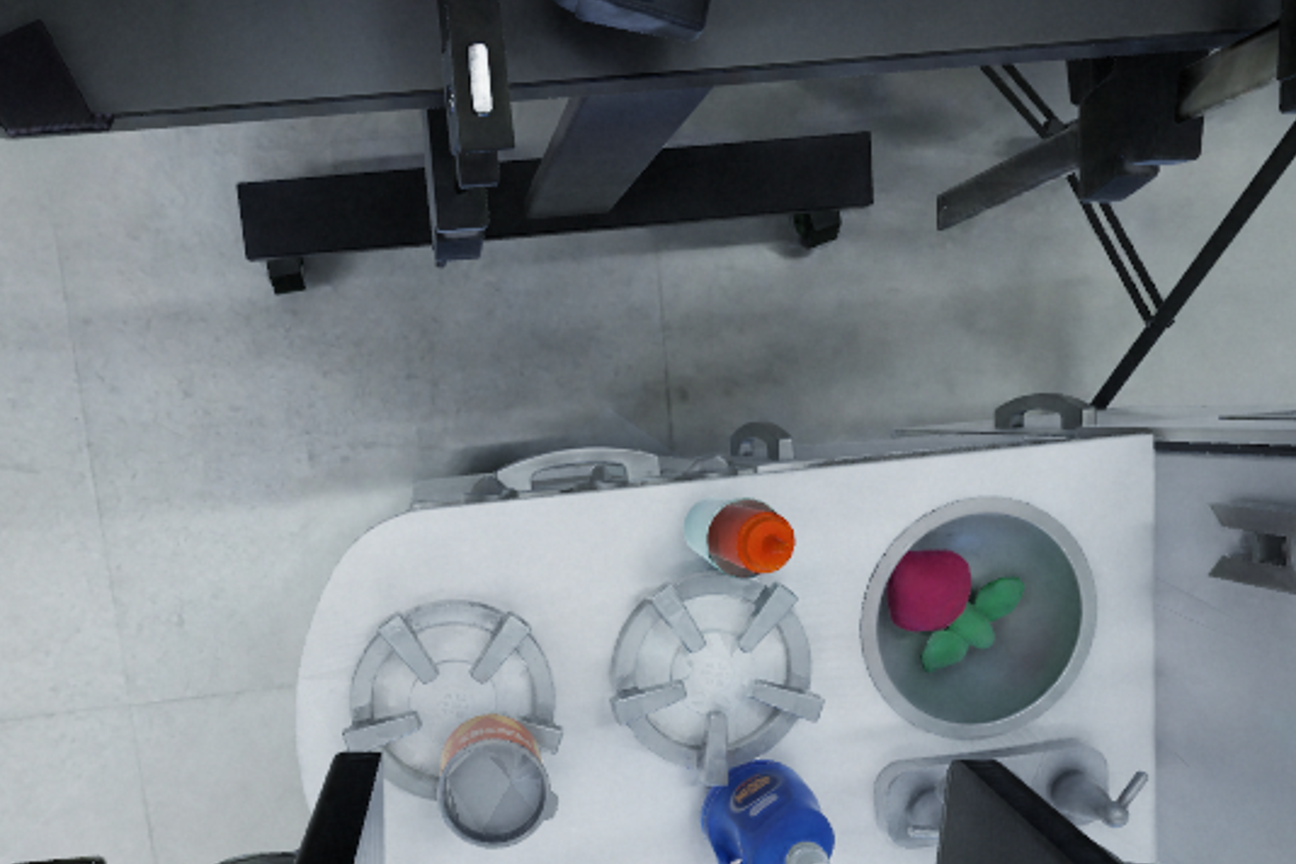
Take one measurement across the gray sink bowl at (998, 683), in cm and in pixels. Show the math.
Actual span ≈ 16.5 cm
Edge pixels: (889, 706), (1066, 529)
Span in pixels = √((1066 − 889)² + (706 − 529)²) = 250 px
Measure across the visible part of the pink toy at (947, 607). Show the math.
Actual span ≈ 8.6 cm
Edge pixels: (923, 669), (966, 561)
Span in pixels = √((966 − 923)² + (669 − 561)²) = 116 px
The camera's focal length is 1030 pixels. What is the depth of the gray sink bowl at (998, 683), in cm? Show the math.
Distance from the camera = focal length × actual span / span in pixels = 1030 × 16.5 / 250 = 68.0 cm
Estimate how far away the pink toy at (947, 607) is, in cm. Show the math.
Distance from the camera = focal length × actual span / span in pixels = 1030 × 8.6 / 116 = 76.4 cm
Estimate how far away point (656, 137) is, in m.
0.71
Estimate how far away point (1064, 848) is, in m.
0.12
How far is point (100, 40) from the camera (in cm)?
30.9
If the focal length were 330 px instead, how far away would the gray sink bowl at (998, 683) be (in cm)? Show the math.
Distance from the camera = focal length × actual span / span in pixels = 330 × 16.5 / 250 = 21.8 cm
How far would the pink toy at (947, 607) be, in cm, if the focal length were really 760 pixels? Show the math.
Distance from the camera = focal length × actual span / span in pixels = 760 × 8.6 / 116 = 56.3 cm
